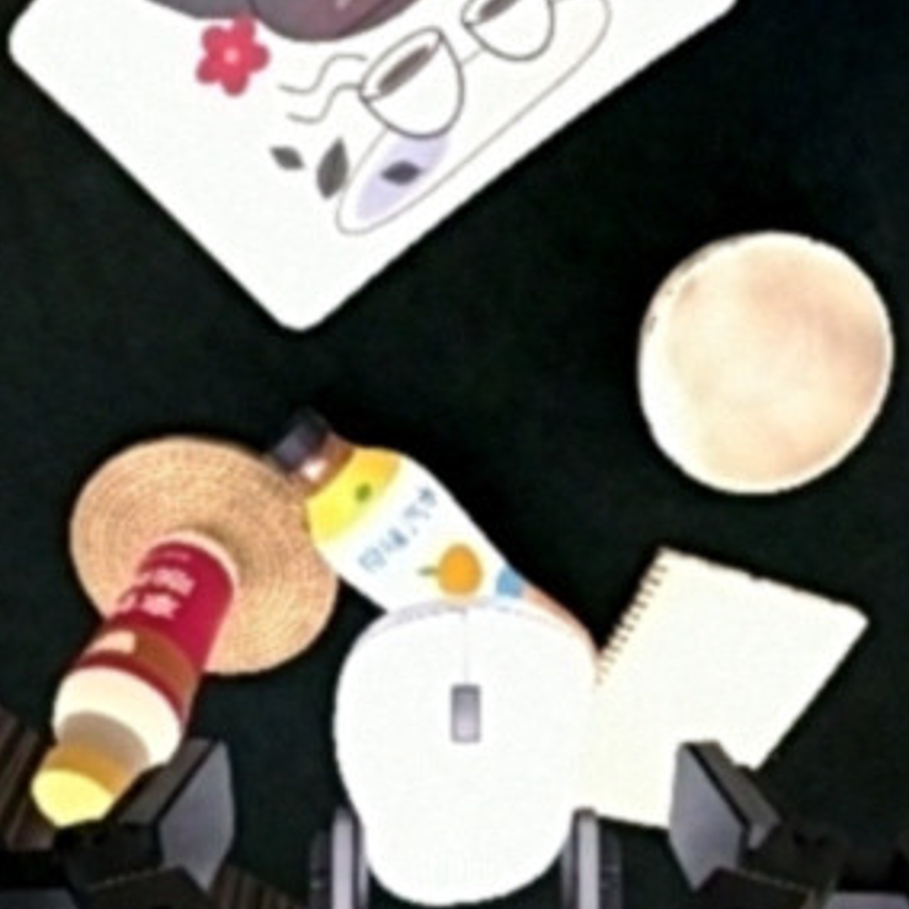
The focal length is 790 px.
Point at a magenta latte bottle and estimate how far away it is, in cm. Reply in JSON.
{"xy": [145, 715], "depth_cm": 30.6}
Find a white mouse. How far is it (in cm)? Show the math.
Pixel: (500, 798)
Edge pixels: (336, 748), (582, 748)
Apparent size = 582 - 336 = 246 px
Actual size: about 5.8 cm
Distance = focal length * actual size / apparent size = 790 * 5.8 / 246 = 18.6 cm
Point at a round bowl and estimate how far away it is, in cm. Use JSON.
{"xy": [737, 337], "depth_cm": 34.7}
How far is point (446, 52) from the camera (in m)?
0.288
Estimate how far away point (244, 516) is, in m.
0.409
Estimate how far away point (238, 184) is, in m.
0.322
